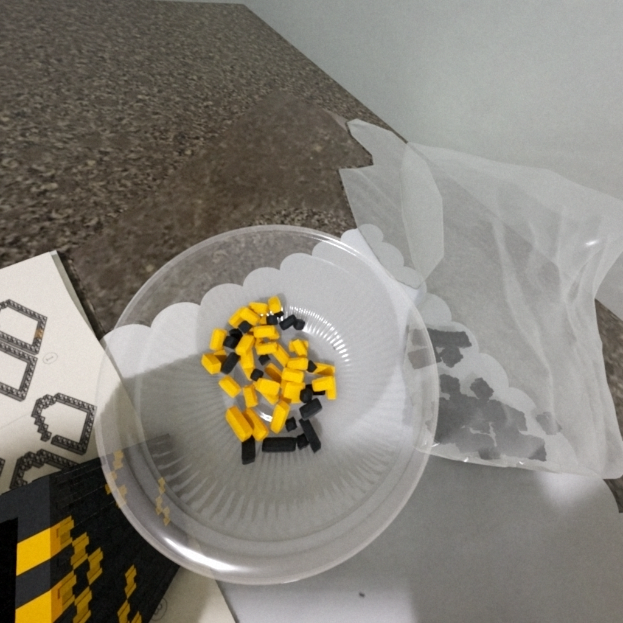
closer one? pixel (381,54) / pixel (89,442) Pixel (89,442).
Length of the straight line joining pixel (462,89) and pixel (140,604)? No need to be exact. Approximately 50cm.
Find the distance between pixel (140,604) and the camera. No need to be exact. Approximately 8cm.
